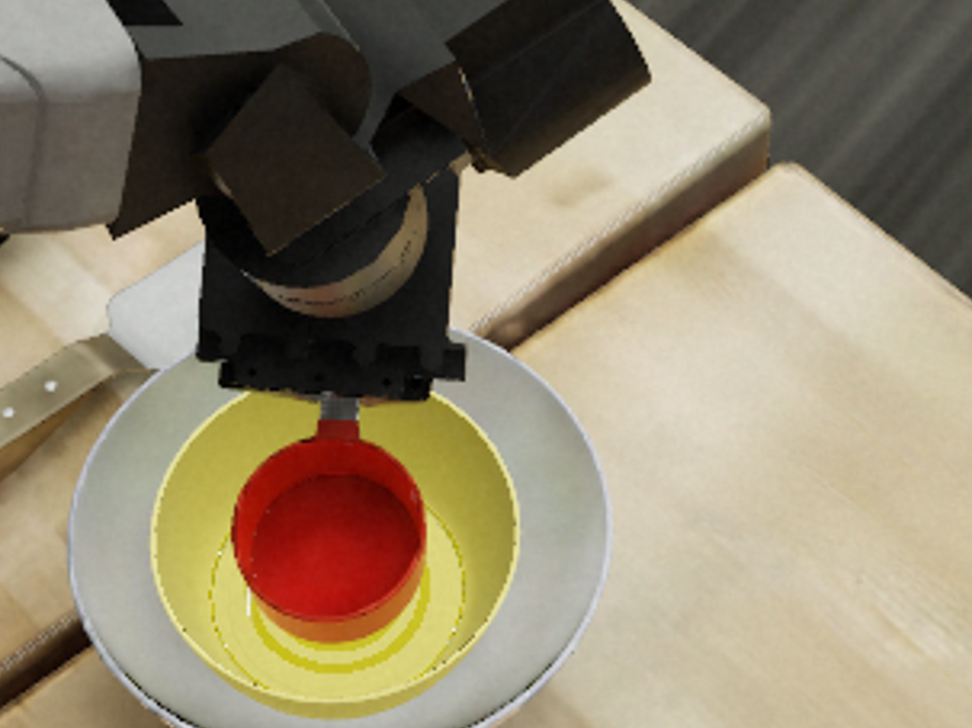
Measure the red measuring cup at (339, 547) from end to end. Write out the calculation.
Actual size ~ 6.6 cm
Edges: (273, 452), (391, 622)
Apparent size = sqrt((391 - 273)**2 + (622 - 452)**2) = 207 px
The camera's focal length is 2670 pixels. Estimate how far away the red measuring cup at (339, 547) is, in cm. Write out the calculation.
Depth = focal length * actual size / apparent size = 2670 * 6.6 / 207 = 85.1 cm
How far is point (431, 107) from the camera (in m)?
0.682
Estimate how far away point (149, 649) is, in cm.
86.2
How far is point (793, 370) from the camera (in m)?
1.008
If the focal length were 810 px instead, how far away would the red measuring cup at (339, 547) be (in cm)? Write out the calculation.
Depth = focal length * actual size / apparent size = 810 * 6.6 / 207 = 25.8 cm
